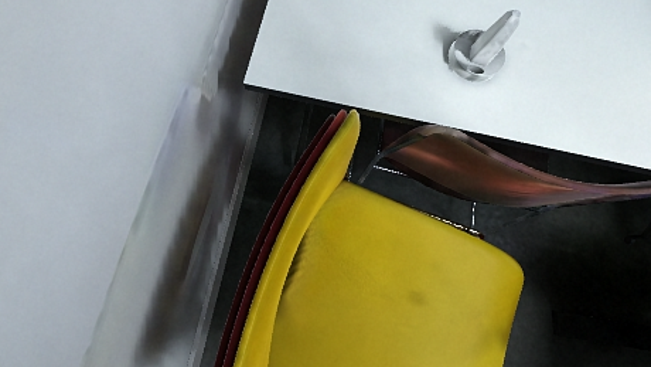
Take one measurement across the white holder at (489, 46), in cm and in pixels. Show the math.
Physical size ~ 7.8 cm
Endpoints: (481, 29), (499, 69)
Size in pixels = sqrt((499 - 481)**2 + (69 - 29)**2) = 44 px
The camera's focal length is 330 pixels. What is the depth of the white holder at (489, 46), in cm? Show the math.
Depth = focal length * physical size / size in pixels = 330 * 7.8 / 44 = 58.5 cm
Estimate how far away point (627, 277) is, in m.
1.235
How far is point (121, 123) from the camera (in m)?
0.377
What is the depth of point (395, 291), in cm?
73.0
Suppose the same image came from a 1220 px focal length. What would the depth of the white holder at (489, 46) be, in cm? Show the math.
Depth = focal length * physical size / size in pixels = 1220 * 7.8 / 44 = 216.3 cm
